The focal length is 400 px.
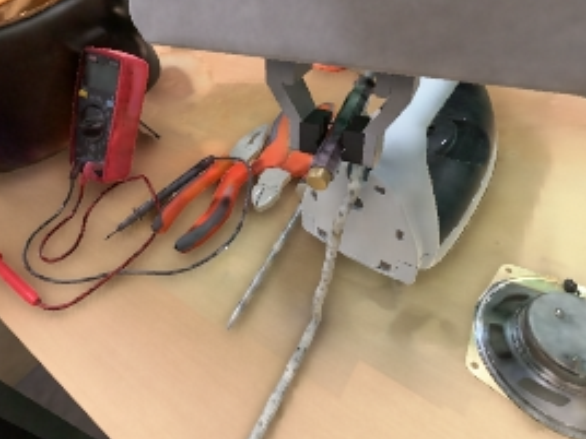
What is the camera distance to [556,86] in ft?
0.407

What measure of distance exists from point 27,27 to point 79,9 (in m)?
0.052

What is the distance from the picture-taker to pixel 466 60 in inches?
5.00

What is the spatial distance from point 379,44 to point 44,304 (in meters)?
0.319

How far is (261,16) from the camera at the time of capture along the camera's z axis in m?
0.144

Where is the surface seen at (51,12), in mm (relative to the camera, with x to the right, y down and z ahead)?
(-233, -200, 335)

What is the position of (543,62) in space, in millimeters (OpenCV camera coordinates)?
(73, -48, 120)

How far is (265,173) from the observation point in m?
0.376

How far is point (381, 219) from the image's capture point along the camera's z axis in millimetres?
257

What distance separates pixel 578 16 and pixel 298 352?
236 mm

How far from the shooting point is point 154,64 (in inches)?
19.15

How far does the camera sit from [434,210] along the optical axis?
10.41 inches

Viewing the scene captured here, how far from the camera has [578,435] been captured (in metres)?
0.256
